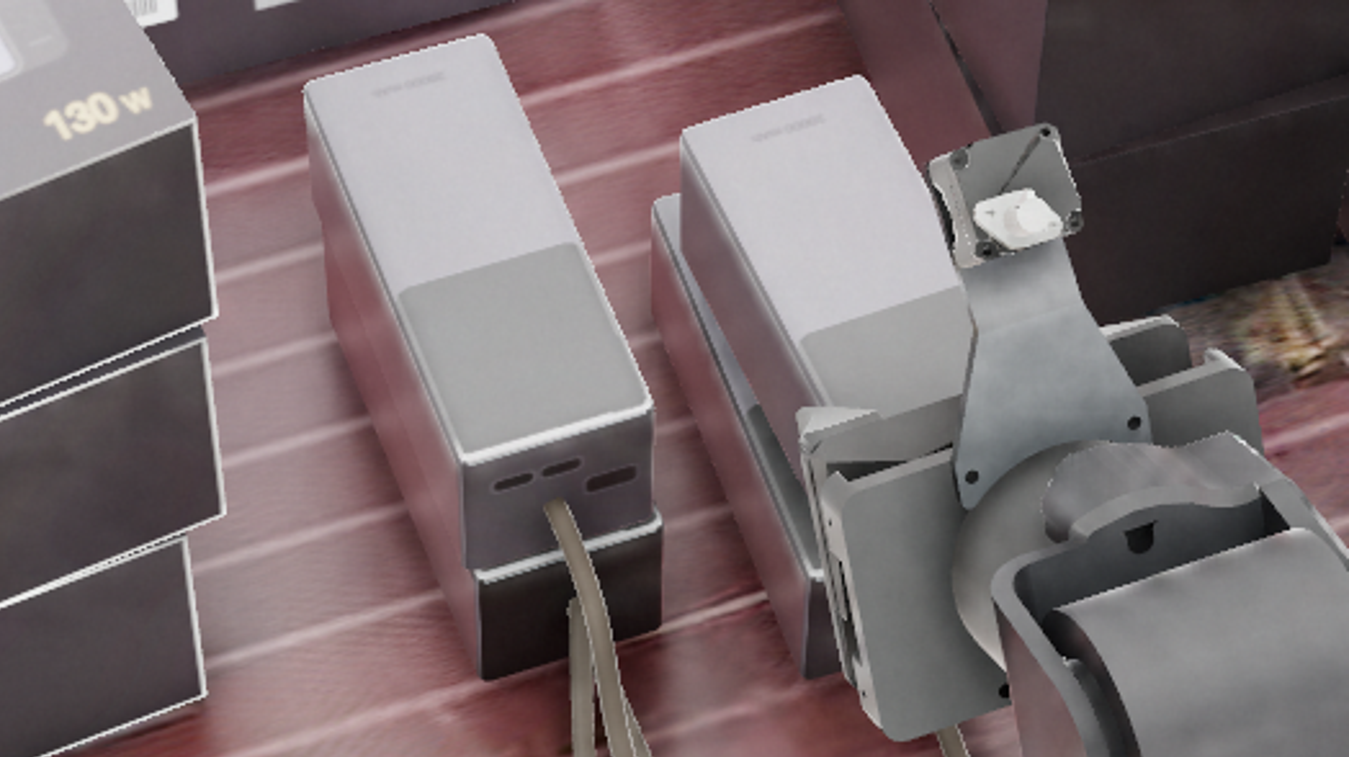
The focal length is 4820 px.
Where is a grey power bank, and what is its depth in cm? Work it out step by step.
Position in the image: (410, 235)
Endpoints: (450, 537), (653, 454)
Size in the image = sqrt((653 - 450)^2 + (537 - 454)^2) = 219 px
Real size: about 5.5 cm
Distance = focal length * real size / size in the image = 4820 * 5.5 / 219 = 121.1 cm
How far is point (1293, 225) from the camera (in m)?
1.302
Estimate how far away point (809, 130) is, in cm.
121.2
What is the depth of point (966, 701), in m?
1.105
